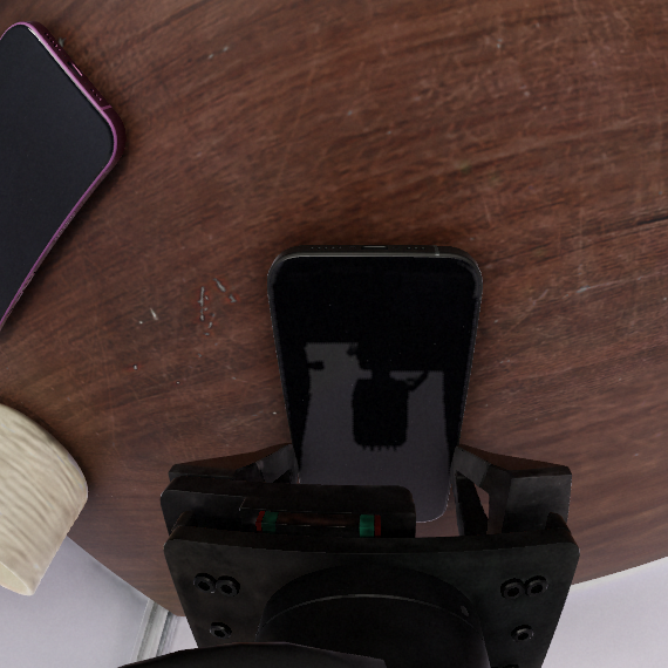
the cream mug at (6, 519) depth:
0.19 m.
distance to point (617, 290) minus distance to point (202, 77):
0.02 m.
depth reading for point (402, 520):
0.10 m.
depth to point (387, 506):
0.11 m.
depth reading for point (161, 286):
0.17 m.
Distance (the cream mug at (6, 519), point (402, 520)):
0.22 m.
